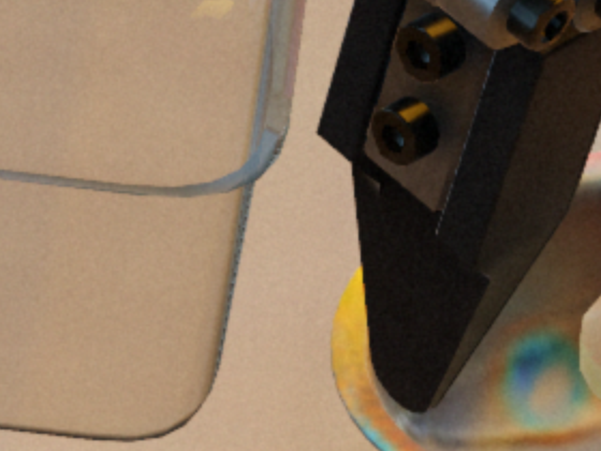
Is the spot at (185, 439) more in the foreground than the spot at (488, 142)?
no
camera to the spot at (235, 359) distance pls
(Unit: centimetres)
46.1 centimeters.
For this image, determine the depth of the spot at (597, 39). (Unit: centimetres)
33.7 centimeters, roughly.
